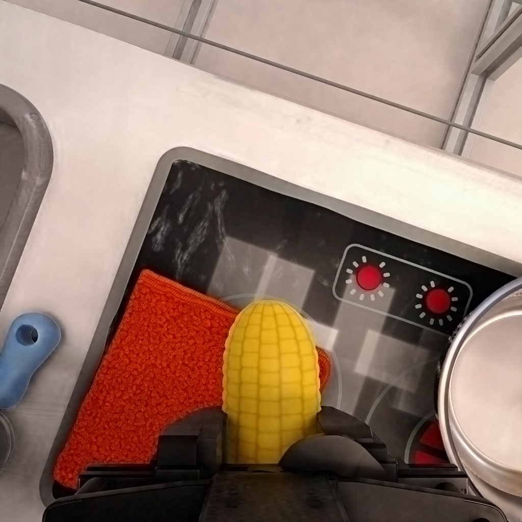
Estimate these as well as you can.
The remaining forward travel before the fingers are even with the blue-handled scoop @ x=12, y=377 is 55 millimetres.
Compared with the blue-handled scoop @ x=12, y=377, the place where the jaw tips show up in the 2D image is lower.
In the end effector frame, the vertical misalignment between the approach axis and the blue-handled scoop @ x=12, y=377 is 14 millimetres up.
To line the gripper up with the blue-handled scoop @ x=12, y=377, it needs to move 118 millimetres left.
